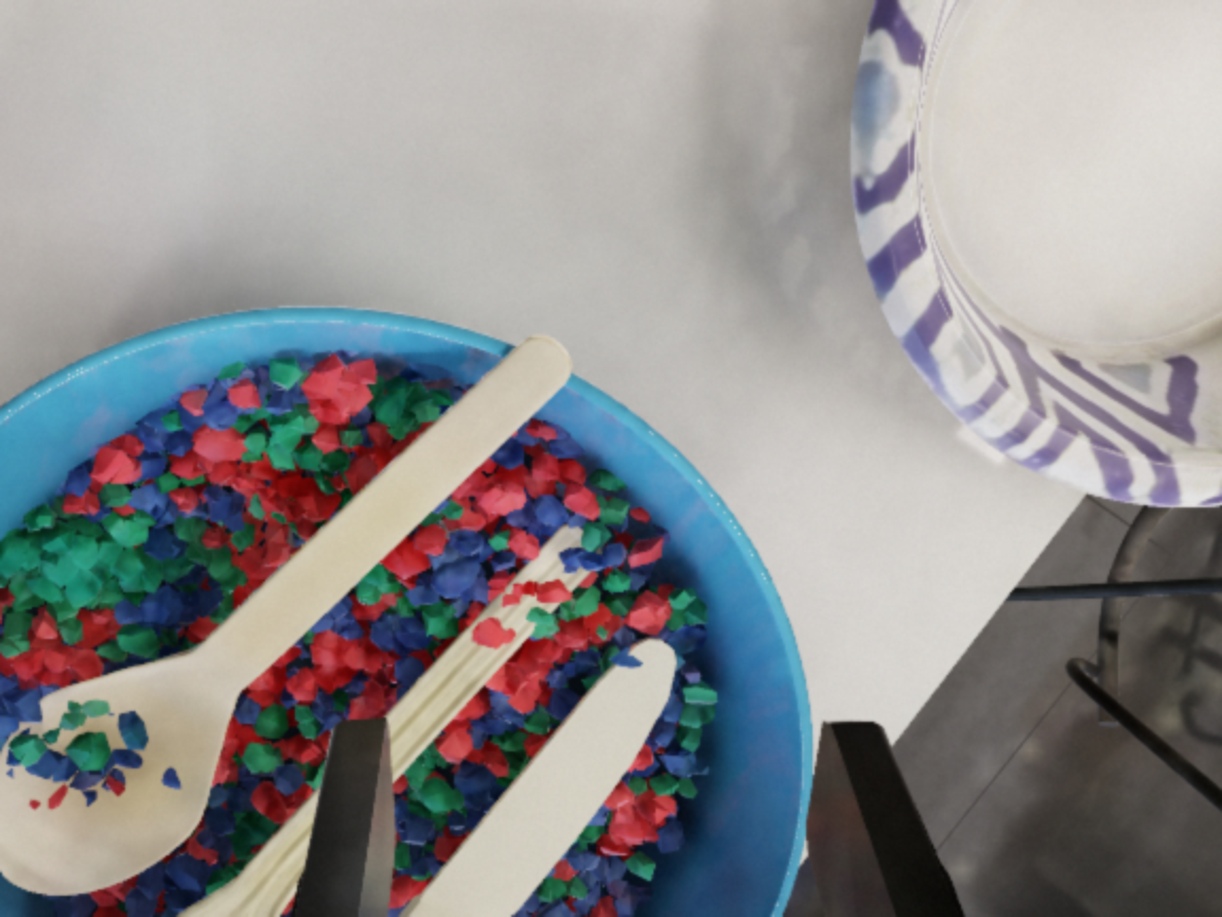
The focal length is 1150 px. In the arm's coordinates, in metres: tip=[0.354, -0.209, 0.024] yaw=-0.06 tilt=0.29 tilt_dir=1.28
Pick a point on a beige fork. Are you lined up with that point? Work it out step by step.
Beige fork: at (414, 735)
Going straight down, the gripper lands at: (543, 550)
Error right in the picture ≈ -0.025 m
Error up in the picture ≈ -0.036 m
Picture right, in the arm's axes = (cos(yaw), sin(yaw)) = (cos(-0.06), sin(-0.06)) = (0.998, -0.060)
Picture up, in the arm's axes = (-sin(yaw), cos(yaw)) = (0.060, 0.998)
Move = error right × picture right + error up × picture up = -0.025 × (0.998, -0.060) + (-0.036) × (0.060, 0.998) = (-0.027, -0.034) m
Target = tip + move = (0.354, -0.209) + (-0.027, -0.034) = (0.327, -0.243) m
Length of the move = √((-0.027)² + (-0.034)²) = 0.043 m
Lined up (within 0.02 m)? 0.043 ≥ 0.02, so no
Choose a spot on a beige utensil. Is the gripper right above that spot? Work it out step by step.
Beige utensil: at (185, 710)
Going straight down, the gripper lands at: (543, 550)
Error right in the picture ≈ -0.069 m
Error up in the picture ≈ -0.032 m
Picture right, in the arm's axes = (cos(yaw), sin(yaw)) = (cos(-0.06), sin(-0.06)) = (0.998, -0.060)
Picture up, in the arm's axes = (-sin(yaw), cos(yaw)) = (0.060, 0.998)
Move = error right × picture right + error up × picture up = -0.069 × (0.998, -0.060) + (-0.032) × (0.060, 0.998) = (-0.071, -0.028) m
Target = tip + move = (0.354, -0.209) + (-0.071, -0.028) = (0.283, -0.237) m
Length of the move = √((-0.071)² + (-0.028)²) = 0.076 m
Lined up (within 0.02 m)? 0.076 ≥ 0.02, so no
